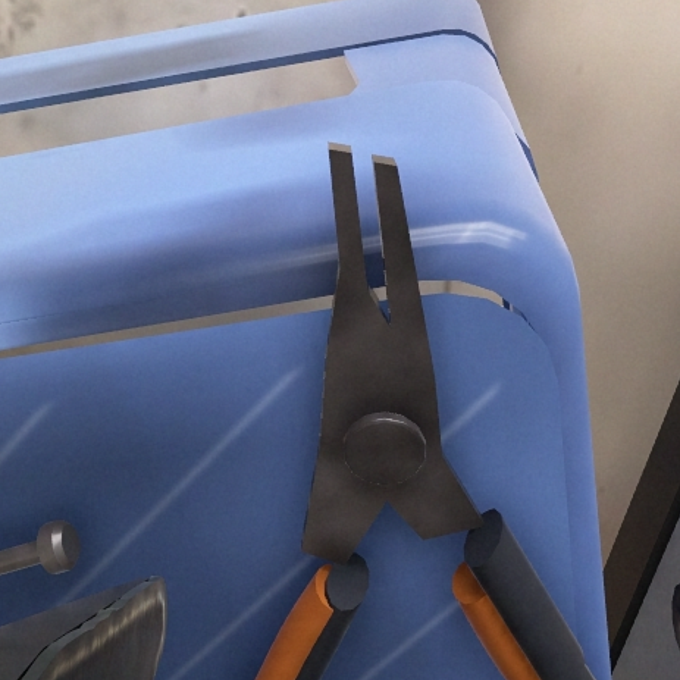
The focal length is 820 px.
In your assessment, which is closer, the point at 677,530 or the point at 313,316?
the point at 313,316

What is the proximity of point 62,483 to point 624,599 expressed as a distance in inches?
17.06

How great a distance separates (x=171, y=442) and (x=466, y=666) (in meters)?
0.064

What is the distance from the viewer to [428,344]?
117mm

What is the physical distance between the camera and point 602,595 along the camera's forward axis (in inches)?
5.60

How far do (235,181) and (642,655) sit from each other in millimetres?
422

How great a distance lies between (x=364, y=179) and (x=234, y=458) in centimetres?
5.0

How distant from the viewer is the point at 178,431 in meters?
0.127

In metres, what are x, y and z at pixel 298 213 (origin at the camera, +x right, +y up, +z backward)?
(-0.006, 0.020, -0.128)

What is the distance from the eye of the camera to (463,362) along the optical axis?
12.1 cm

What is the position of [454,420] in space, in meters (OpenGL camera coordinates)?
(0.017, -0.012, -0.125)

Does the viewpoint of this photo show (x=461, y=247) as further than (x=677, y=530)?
No

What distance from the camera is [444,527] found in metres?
0.128

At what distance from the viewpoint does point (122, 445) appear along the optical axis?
12.8 centimetres

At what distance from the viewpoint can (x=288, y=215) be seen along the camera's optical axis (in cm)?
12.8

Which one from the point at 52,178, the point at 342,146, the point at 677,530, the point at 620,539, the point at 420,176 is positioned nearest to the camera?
the point at 342,146

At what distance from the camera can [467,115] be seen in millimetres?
159
